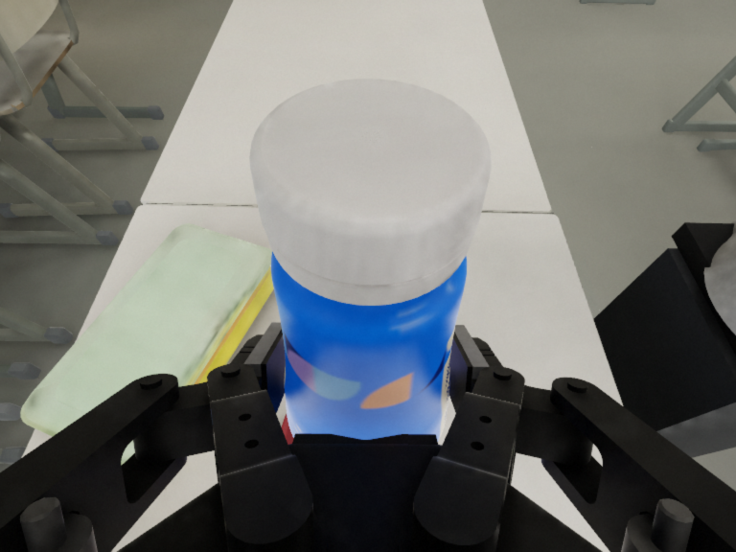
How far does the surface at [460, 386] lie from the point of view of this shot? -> Roughly 124 mm.
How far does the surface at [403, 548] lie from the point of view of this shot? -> Roughly 58 mm.
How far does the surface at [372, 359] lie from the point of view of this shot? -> Roughly 81 mm.
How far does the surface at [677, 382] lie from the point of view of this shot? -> Roughly 346 mm.
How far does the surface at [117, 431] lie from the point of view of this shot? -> Roughly 84 mm.
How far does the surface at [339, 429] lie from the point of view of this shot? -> Roughly 114 mm.
